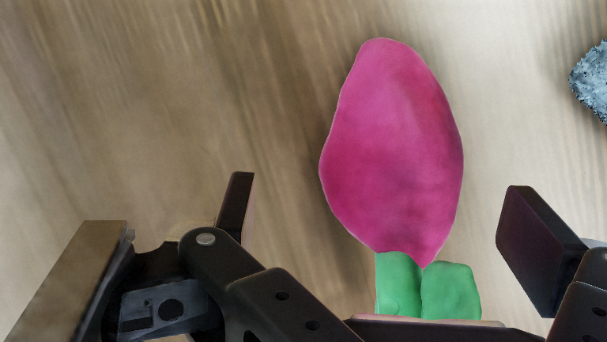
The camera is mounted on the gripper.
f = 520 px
Query: Tell me how far into the scene pixel x=588, y=175 sits, measured from the camera.
Result: 20.6 centimeters
Query: How much more remote from the camera is pixel x=65, y=20 than the pink plush toy at x=386, y=92?
Result: 3.5 centimeters
Query: What's the depth to pixel x=61, y=182?
Result: 21.0 centimeters
Query: Give me the range from the camera to pixel x=11, y=229.
Result: 21.6 centimeters
Query: Is pixel x=124, y=264 less than 20 centimeters out from the lens?
Result: yes
Query: Give me the range from the camera to pixel x=473, y=36.
Result: 19.1 centimeters
Query: Let me know the depth of pixel x=24, y=138.
Result: 20.5 centimeters
